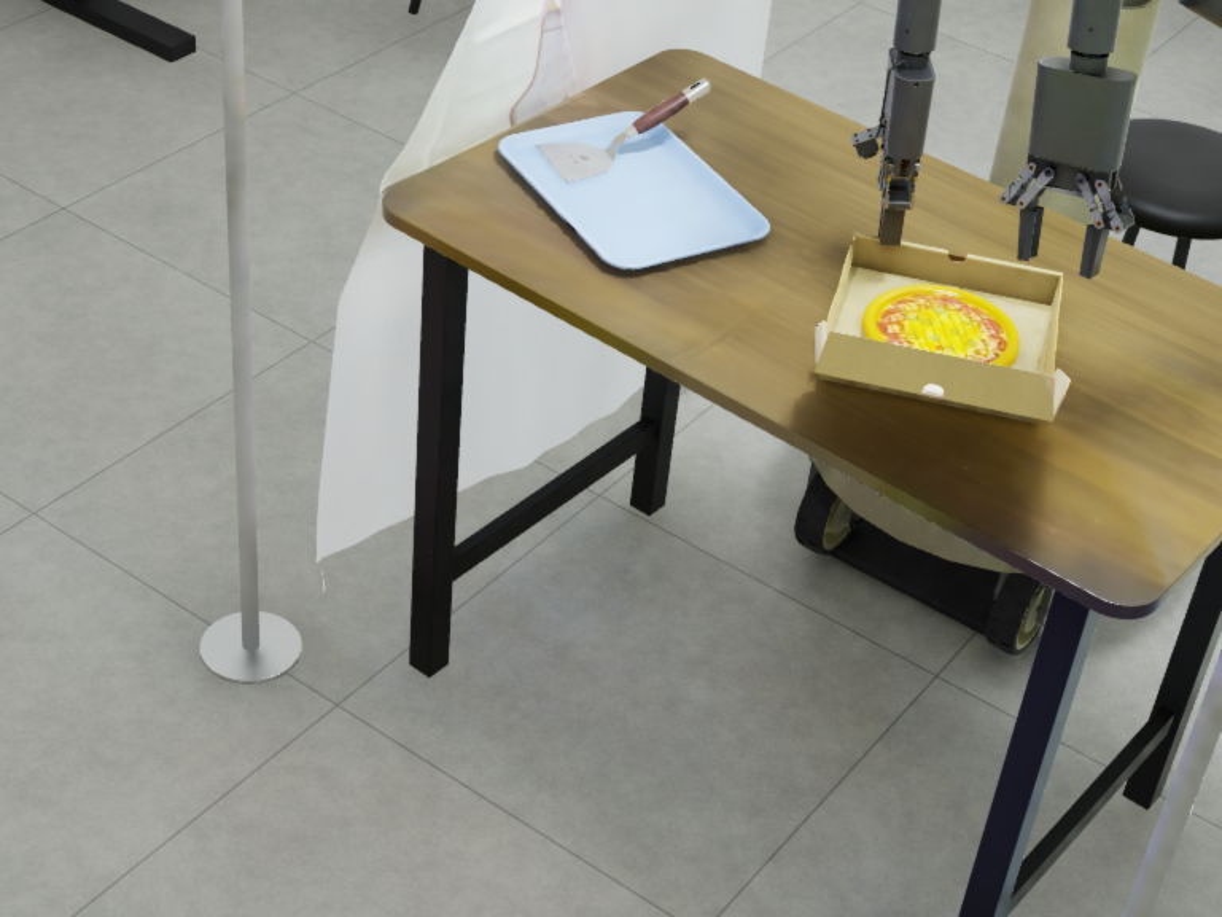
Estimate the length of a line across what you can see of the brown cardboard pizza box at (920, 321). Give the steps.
True size ≈ 25.1 cm
Edge pixels: (832, 304), (1056, 349)
Size in the image = √((1056 − 832)² + (349 − 304)²) = 228 px
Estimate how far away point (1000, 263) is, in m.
2.339
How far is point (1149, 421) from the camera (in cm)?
219.9
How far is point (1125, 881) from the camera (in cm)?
266.7
